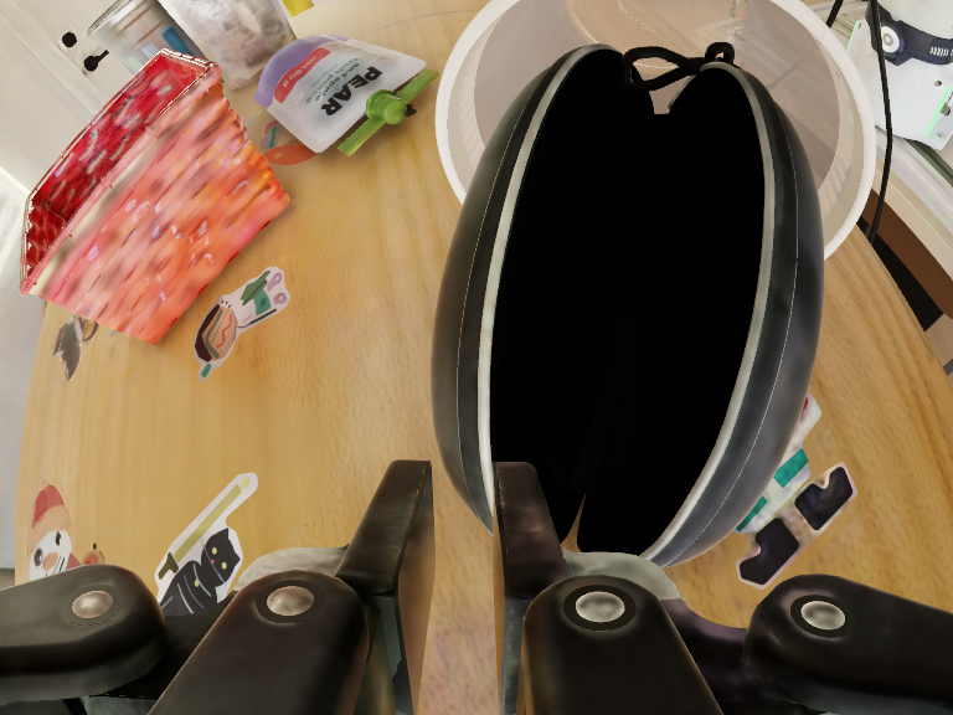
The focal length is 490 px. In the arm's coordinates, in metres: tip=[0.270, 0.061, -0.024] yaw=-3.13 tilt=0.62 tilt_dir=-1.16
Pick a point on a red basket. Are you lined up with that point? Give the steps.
Red basket: at (142, 220)
Where the gripper would land, going straight down: (501, 527)
Gap right in the image ≈ -0.156 m
Gap up in the image ≈ 0.120 m
Image right, in the arm's axes = (cos(yaw), sin(yaw)) = (cos(-3.13), sin(-3.13)) = (-1.000, -0.012)
Image up, in the arm's axes = (-sin(yaw), cos(yaw)) = (0.012, -1.000)
Move = gap right × image right + gap up × image up = -0.156 × (-1.000, -0.012) + 0.120 × (0.012, -1.000) = (0.157, -0.118) m
Target = tip + move = (0.270, 0.061) + (0.157, -0.118) = (0.427, -0.057) m
Length of the move = √(0.157² + (-0.118)²) = 0.196 m
Lined up (within 0.02 m)? 0.196 ≥ 0.02, so no
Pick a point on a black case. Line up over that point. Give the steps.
Black case: at (689, 220)
Where the gripper would land, going straight down: (501, 527)
Gap right in the image ≈ 0.057 m
Gap up in the image ≈ 0.080 m
Image right, in the arm's axes = (cos(yaw), sin(yaw)) = (cos(-3.13), sin(-3.13)) = (-1.000, -0.012)
Image up, in the arm's axes = (-sin(yaw), cos(yaw)) = (0.012, -1.000)
Move = gap right × image right + gap up × image up = 0.057 × (-1.000, -0.012) + 0.080 × (0.012, -1.000) = (-0.056, -0.081) m
Target = tip + move = (0.270, 0.061) + (-0.056, -0.081) = (0.214, -0.020) m
Length of the move = √((-0.056)² + (-0.081)²) = 0.098 m
Already lined up (within 0.02 m)? 0.098 ≥ 0.02, so no
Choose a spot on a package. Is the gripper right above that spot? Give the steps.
Package: at (312, 97)
Where the gripper would land, going straight down: (501, 527)
Gap right in the image ≈ -0.111 m
Gap up in the image ≈ 0.229 m
Image right, in the arm's axes = (cos(yaw), sin(yaw)) = (cos(-3.13), sin(-3.13)) = (-1.000, -0.012)
Image up, in the arm's axes = (-sin(yaw), cos(yaw)) = (0.012, -1.000)
Move = gap right × image right + gap up × image up = -0.111 × (-1.000, -0.012) + 0.229 × (0.012, -1.000) = (0.114, -0.228) m
Target = tip + move = (0.270, 0.061) + (0.114, -0.228) = (0.384, -0.167) m
Length of the move = √(0.114² + (-0.228)²) = 0.255 m
Lined up (within 0.02 m)? 0.255 ≥ 0.02, so no
